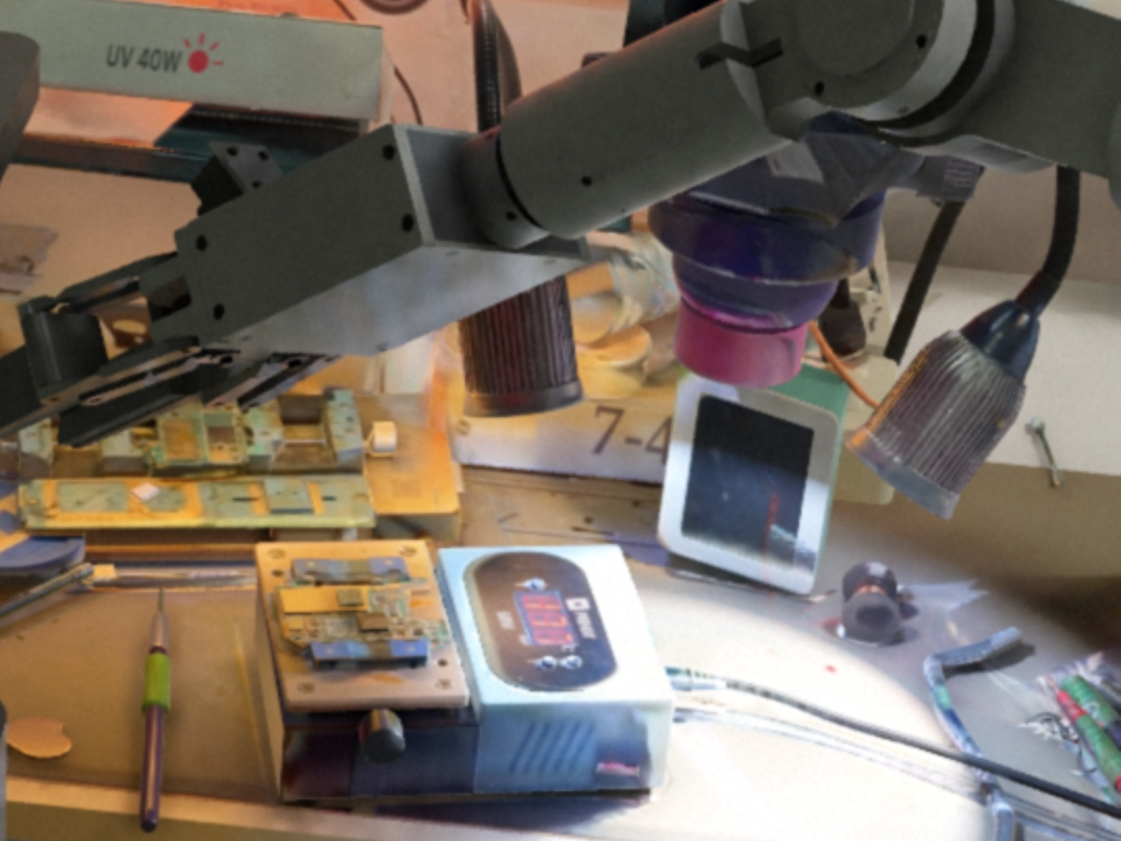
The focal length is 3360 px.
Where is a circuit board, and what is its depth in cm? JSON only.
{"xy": [295, 603], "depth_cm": 133.2}
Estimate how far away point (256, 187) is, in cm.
109.2
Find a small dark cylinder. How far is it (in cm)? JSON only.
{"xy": [879, 588], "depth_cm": 144.8}
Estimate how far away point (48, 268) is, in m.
1.599
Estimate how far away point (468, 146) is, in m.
1.037
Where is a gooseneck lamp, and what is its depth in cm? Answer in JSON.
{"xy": [488, 94], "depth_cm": 130.6}
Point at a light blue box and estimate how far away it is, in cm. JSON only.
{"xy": [524, 642], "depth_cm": 133.5}
